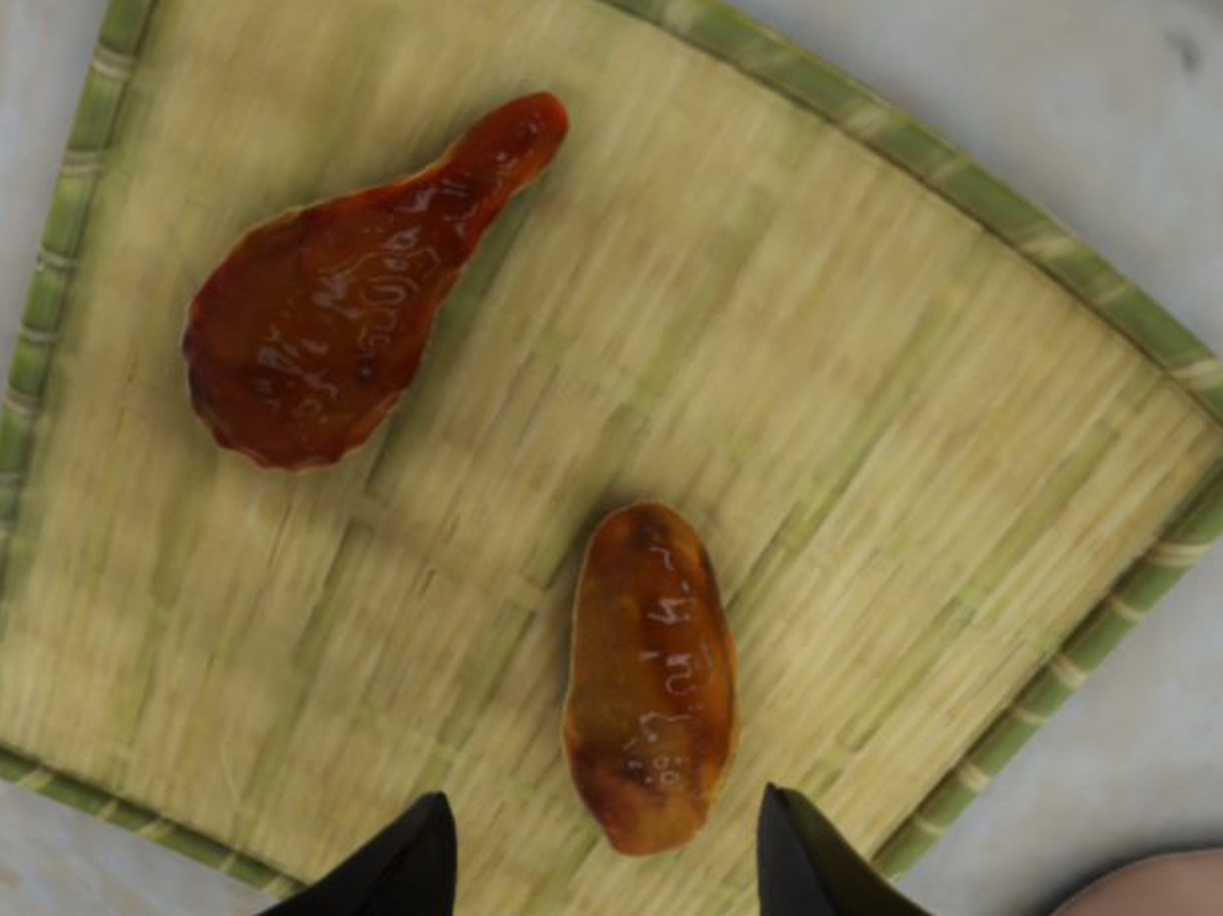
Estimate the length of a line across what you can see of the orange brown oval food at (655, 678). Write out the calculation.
Physical size ≈ 2.9 cm
Endpoints: (570, 678), (736, 678)
Size in pixels = 736 - 570 = 166 px
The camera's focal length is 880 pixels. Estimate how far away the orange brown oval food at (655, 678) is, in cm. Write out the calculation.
Depth = focal length * physical size / size in pixels = 880 * 2.9 / 166 = 15.4 cm
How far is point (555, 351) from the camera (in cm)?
14.4
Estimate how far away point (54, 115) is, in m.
0.135
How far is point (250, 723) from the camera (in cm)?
17.5
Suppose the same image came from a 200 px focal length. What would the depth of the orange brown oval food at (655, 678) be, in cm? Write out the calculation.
Depth = focal length * physical size / size in pixels = 200 * 2.9 / 166 = 3.5 cm
